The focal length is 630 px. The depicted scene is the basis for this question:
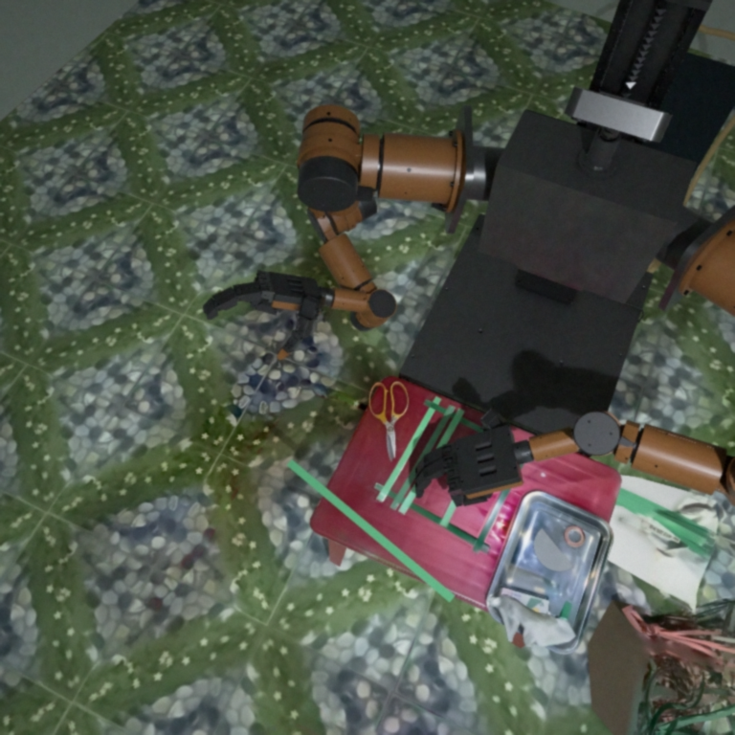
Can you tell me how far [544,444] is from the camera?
1214mm

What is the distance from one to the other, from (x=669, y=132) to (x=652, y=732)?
173.8 cm

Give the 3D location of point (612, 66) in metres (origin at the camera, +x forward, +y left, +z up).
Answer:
(1.207, -0.472, 0.581)

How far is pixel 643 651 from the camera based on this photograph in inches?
65.43

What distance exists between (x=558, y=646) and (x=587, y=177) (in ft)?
3.06

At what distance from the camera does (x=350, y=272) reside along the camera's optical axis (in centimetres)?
156.5

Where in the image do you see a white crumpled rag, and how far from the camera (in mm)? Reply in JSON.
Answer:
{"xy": [543, 636], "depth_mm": 1263}

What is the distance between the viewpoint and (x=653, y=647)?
167.1 centimetres

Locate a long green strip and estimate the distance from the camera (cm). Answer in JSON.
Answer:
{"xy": [342, 507], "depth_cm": 143.5}

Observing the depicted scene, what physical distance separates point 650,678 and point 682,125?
5.351 ft

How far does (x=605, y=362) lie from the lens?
167.7 centimetres

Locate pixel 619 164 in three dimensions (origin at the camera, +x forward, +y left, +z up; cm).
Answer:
(115.9, -46.7, 37.7)

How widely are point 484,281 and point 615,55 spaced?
71.6 centimetres

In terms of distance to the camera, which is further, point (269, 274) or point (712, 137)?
point (712, 137)

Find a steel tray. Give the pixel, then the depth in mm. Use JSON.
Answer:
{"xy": [582, 592], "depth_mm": 1342}

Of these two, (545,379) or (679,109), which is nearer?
(545,379)

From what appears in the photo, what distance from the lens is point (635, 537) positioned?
1.82 m

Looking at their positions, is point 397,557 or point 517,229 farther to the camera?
point 397,557

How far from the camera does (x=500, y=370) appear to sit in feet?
5.49

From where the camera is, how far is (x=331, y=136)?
48.89 inches

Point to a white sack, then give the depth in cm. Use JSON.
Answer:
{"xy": [644, 558], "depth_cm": 179.1}
